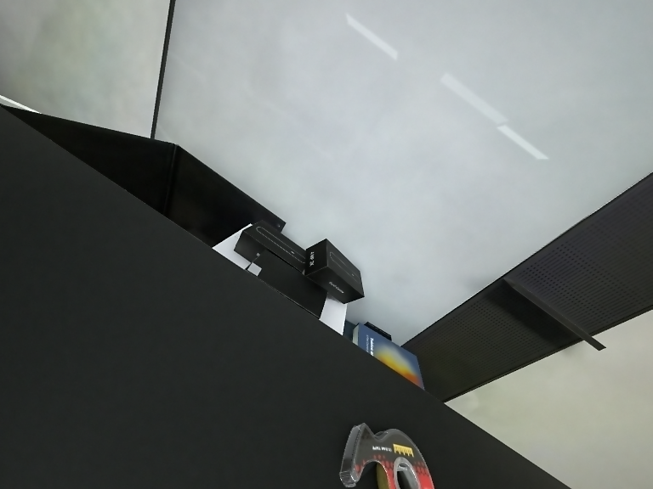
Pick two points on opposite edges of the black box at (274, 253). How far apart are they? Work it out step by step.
Physical size ≈ 19.2 cm
Edges: (242, 231), (301, 272)
Size in the image = √((301 − 242)² + (272 − 231)²) = 72 px
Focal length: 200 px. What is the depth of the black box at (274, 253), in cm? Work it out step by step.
Depth = focal length × physical size ÷ size in the image = 200 × 19.2 ÷ 72 = 53.3 cm
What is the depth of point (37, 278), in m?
0.16
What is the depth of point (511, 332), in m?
0.65
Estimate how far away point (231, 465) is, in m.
0.14
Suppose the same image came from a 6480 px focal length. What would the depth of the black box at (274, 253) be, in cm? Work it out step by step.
Depth = focal length × physical size ÷ size in the image = 6480 × 19.2 ÷ 72 = 1728.0 cm
